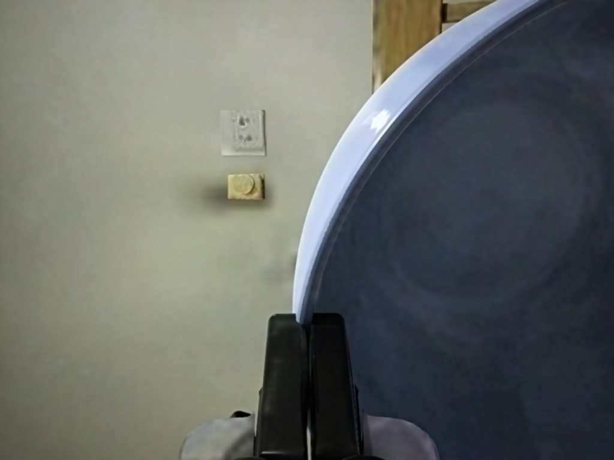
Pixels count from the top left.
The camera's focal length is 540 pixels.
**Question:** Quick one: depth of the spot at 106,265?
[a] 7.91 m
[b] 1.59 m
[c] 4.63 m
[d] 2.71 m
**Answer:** b

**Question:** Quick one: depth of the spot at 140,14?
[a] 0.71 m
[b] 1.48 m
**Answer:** b

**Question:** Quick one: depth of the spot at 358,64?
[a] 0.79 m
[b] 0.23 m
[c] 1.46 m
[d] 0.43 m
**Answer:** c

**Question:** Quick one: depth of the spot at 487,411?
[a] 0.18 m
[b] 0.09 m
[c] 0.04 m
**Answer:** a

